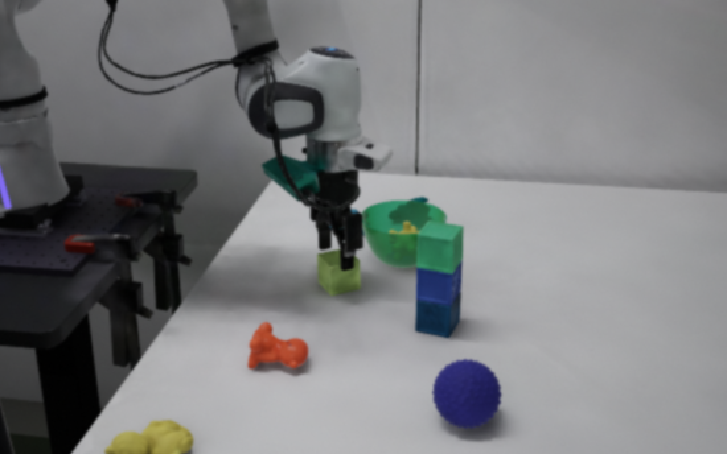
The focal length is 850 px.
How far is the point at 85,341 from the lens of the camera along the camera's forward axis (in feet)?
4.815

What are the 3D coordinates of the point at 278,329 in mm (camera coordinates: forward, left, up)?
(1310, 131, -157)

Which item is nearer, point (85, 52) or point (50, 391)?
point (50, 391)

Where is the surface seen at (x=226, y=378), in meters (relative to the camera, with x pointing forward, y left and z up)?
(1.189, 0.190, -0.211)

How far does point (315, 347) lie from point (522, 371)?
0.986ft

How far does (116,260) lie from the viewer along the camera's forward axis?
126.4 centimetres

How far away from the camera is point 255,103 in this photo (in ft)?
4.048

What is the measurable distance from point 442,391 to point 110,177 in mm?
819

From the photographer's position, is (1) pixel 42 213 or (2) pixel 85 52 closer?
(1) pixel 42 213

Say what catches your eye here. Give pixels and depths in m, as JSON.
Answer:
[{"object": "green block", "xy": [446, 256], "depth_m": 1.234}, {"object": "red toy", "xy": [267, 345], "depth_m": 1.204}, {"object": "purple ball", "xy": [463, 401], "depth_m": 1.052}, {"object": "yellow toy", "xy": [169, 433], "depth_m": 1.032}, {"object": "dark blue block", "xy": [442, 326], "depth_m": 1.281}]

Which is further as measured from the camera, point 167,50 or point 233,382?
point 167,50

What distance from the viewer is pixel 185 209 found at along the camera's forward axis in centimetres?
205.8

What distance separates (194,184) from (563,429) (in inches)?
32.66

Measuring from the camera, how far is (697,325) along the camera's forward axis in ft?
4.328

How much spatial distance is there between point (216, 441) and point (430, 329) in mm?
381

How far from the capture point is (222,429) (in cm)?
108.4

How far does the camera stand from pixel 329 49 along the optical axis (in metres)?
1.270

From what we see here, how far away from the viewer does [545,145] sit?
184.7 centimetres
